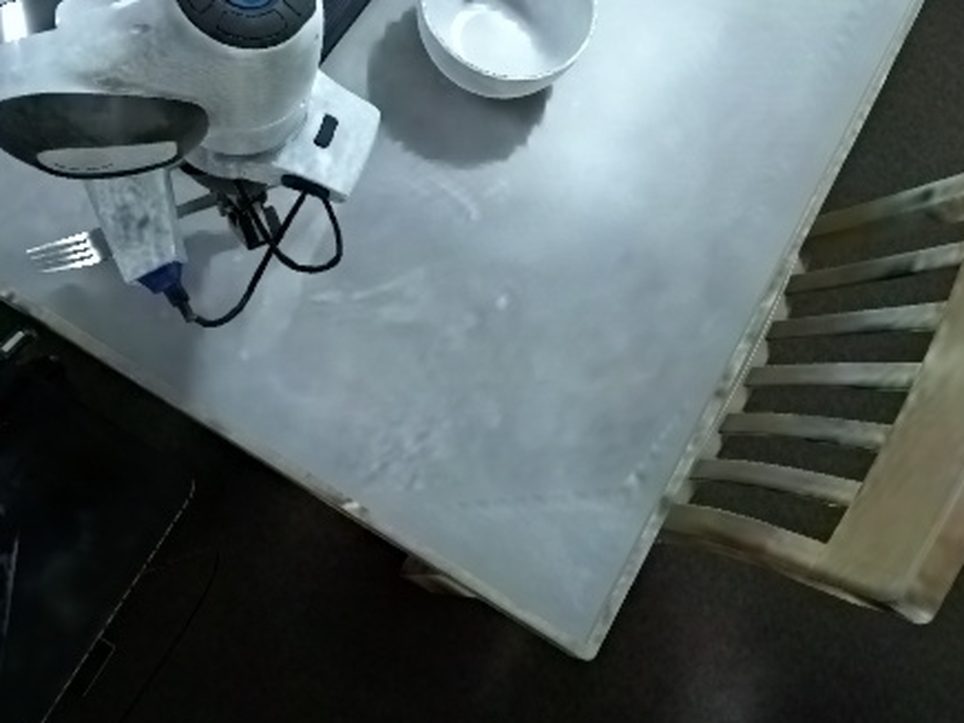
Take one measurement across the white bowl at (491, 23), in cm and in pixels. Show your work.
Actual size ≈ 15.5 cm
Edges: (416, 7), (596, 7)
Size in the image = 596 − 416 = 180 px
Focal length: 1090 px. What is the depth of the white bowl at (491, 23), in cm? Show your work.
Depth = focal length × actual size / size in the image = 1090 × 15.5 / 180 = 93.9 cm
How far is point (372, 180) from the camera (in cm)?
93.0
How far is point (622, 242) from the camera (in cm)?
95.7
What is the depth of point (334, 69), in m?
0.952
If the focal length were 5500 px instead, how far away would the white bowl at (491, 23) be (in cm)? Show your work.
Depth = focal length × actual size / size in the image = 5500 × 15.5 / 180 = 473.6 cm
